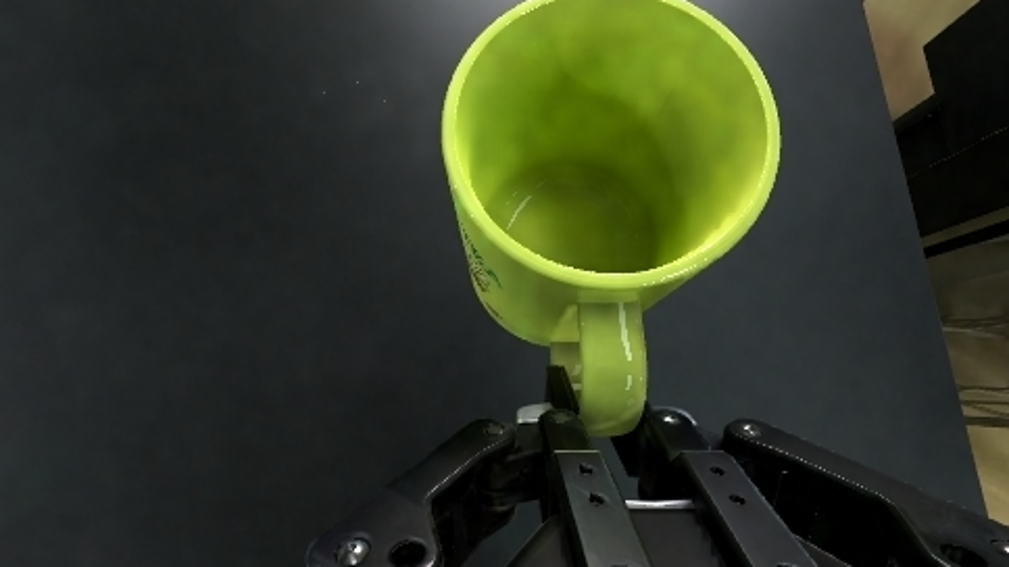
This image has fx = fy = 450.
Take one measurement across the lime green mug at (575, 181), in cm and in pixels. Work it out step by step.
Real span ~ 7.7 cm
Edge pixels: (444, 105), (712, 261)
Apparent span = sqrt((712 - 444)**2 + (261 - 105)**2) = 310 px
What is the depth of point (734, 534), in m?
0.076
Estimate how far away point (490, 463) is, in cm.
10.9
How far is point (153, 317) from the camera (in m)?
0.328
